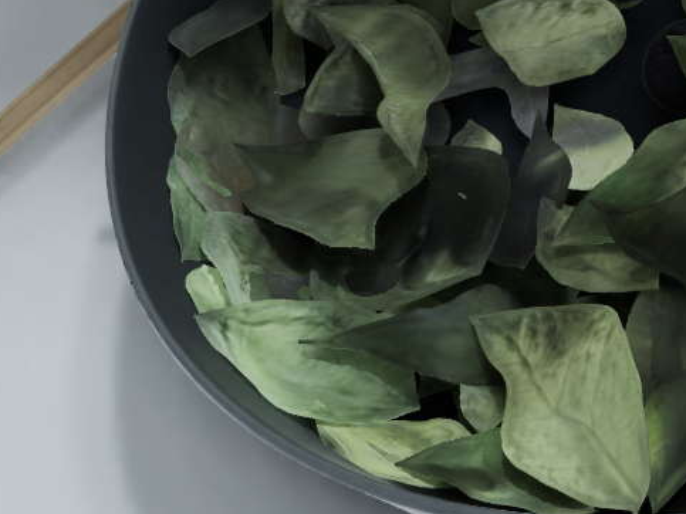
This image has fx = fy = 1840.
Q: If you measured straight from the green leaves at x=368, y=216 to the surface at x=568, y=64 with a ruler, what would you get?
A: 1.6 in
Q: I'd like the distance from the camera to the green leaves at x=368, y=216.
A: 12.0 in
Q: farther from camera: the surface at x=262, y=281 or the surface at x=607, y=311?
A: the surface at x=262, y=281
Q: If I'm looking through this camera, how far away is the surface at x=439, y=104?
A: 12.7 in
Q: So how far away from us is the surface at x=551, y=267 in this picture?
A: 10.6 in
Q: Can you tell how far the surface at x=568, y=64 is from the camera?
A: 12.1 in
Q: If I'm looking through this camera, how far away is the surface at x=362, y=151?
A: 12.3 in
